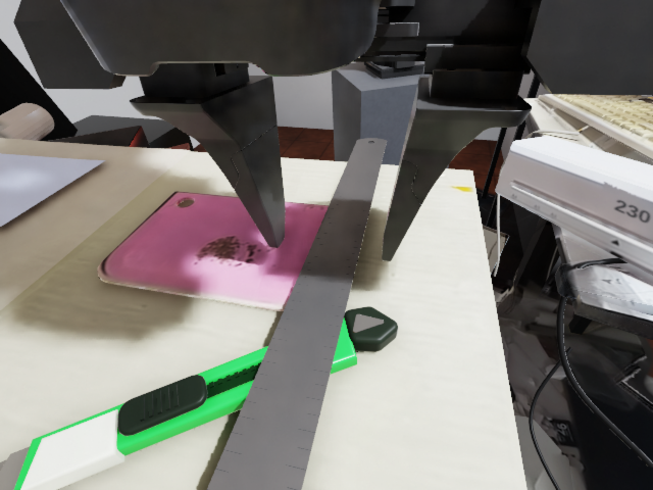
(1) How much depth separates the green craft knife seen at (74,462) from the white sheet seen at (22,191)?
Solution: 14.3 cm
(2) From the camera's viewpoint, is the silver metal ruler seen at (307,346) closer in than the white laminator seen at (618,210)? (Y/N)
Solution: Y
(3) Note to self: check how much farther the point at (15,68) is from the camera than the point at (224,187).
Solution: 85.3 cm
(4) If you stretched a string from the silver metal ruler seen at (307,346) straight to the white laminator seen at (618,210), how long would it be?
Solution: 34.0 cm
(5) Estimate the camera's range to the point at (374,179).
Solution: 23.1 cm
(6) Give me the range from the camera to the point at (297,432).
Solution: 10.2 cm
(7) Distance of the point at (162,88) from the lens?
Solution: 11.1 cm
